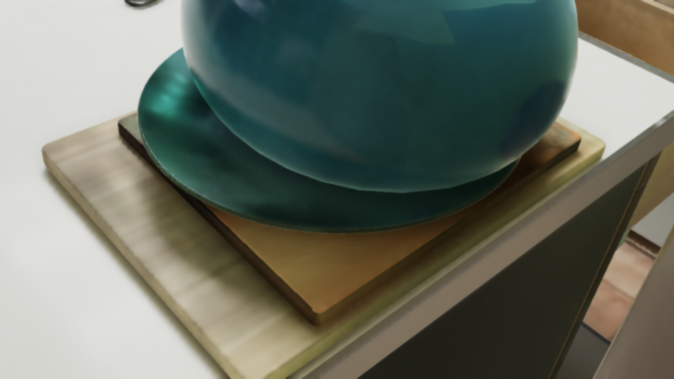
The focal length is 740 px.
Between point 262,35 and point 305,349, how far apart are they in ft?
0.450

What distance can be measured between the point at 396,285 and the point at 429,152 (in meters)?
0.070

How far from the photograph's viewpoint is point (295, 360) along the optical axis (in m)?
0.318

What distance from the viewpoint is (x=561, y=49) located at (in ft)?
1.126

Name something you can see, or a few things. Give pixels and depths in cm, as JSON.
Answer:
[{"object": "wooden board", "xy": [189, 287], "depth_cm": 34.1}]

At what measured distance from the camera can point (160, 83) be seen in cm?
41.3

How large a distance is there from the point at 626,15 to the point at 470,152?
0.692 metres

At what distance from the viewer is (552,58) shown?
337 mm

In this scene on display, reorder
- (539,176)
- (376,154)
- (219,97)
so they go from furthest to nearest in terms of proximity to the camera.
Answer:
(539,176) > (219,97) > (376,154)

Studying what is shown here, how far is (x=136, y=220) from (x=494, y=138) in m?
0.181

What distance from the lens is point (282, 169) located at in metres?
0.382

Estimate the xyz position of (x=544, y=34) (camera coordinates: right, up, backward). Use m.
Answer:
(0.093, 0.070, -0.331)

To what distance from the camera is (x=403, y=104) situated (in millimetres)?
311

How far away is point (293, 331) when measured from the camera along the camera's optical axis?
32.7 cm

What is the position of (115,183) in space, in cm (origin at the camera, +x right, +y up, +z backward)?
(-11.8, 0.3, -39.1)

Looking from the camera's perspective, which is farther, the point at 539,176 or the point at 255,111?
the point at 539,176

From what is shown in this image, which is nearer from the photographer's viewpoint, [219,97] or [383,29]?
[383,29]

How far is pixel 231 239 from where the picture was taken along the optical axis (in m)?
0.361
